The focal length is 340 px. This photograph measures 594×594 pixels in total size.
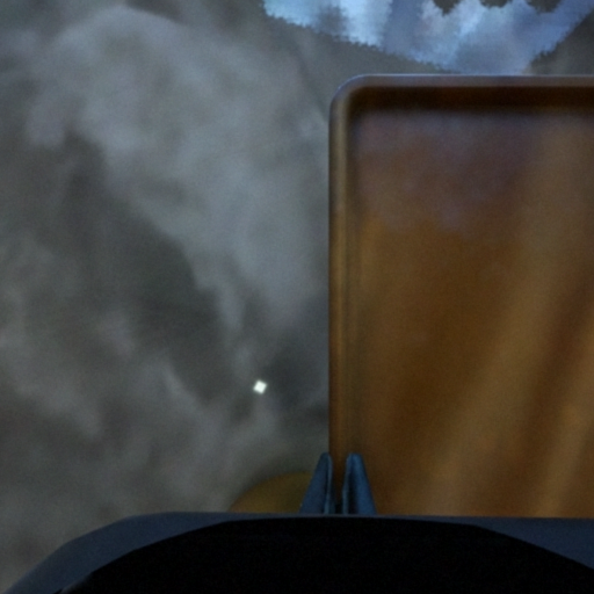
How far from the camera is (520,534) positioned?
1.3cm

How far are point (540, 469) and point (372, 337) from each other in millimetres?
70

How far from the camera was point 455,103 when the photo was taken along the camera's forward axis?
3.77 inches

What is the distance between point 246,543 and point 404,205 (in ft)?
0.340

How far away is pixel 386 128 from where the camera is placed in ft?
0.332

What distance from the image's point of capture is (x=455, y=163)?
99 millimetres

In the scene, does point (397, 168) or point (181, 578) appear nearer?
point (181, 578)

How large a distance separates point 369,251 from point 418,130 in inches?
1.70

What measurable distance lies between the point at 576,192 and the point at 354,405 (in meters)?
0.102

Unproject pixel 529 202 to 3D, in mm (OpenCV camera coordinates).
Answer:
(78, -32, 96)

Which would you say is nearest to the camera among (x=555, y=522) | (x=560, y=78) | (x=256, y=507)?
(x=555, y=522)

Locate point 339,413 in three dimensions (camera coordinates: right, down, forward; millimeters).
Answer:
(15, 34, 108)

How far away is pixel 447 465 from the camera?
4.37 inches

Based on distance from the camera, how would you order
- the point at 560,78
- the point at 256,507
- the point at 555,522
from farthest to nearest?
1. the point at 256,507
2. the point at 560,78
3. the point at 555,522

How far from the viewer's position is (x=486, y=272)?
101mm

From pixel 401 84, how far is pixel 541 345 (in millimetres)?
96

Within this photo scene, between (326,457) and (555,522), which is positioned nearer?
(555,522)

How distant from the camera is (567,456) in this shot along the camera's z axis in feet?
0.340

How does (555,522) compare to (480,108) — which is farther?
(480,108)

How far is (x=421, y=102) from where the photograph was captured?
0.320 ft

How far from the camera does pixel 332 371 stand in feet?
0.350

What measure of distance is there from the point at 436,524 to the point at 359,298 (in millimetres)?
96

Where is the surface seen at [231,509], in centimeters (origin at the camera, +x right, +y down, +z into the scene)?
(-2.9, 10.7, 20.1)
